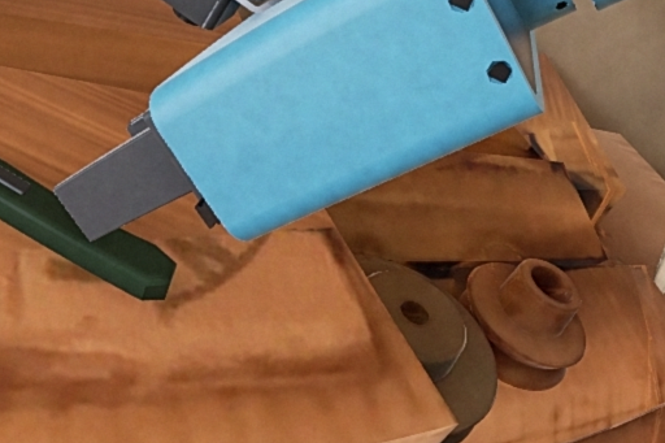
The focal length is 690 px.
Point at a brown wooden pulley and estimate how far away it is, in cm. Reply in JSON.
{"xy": [544, 307], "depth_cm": 53.8}
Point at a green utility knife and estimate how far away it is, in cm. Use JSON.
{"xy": [117, 251], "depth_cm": 26.1}
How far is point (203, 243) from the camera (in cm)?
31.0
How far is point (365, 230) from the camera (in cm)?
58.2
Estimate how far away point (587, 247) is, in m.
0.753
